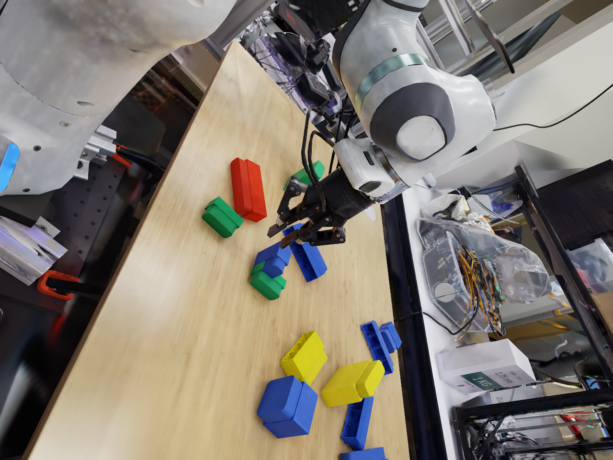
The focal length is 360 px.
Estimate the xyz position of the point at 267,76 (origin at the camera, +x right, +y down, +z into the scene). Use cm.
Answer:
(-11.4, -45.4, 105.6)

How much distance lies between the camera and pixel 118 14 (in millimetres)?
209

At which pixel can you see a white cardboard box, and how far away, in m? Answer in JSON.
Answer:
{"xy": [505, 369], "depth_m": 0.963}

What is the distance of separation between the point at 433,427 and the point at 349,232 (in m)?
0.56

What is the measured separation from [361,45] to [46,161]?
0.37 meters

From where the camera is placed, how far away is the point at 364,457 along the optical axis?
650mm

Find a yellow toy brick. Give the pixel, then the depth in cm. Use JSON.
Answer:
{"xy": [331, 394], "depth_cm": 66.1}

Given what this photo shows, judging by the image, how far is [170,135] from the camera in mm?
1331

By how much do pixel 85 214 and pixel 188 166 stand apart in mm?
189

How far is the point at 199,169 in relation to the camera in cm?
66.3

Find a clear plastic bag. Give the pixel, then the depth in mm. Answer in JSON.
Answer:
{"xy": [517, 276], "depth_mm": 1155}

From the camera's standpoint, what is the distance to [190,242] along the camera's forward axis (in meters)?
0.58

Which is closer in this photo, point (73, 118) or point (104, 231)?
point (73, 118)

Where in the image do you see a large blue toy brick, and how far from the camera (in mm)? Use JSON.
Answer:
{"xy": [296, 413], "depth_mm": 519}

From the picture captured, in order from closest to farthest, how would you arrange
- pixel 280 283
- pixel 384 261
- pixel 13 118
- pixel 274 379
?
pixel 13 118, pixel 274 379, pixel 280 283, pixel 384 261

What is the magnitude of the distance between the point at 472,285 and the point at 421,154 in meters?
0.93

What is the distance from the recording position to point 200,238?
1.956 feet

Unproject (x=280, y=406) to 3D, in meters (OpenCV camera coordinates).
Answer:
(-0.038, 0.256, 0.517)

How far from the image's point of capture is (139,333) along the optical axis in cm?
45.2

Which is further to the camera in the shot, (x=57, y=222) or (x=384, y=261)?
(x=384, y=261)

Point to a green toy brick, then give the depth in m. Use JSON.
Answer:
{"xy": [273, 288], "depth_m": 0.642}

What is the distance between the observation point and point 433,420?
3.085 ft
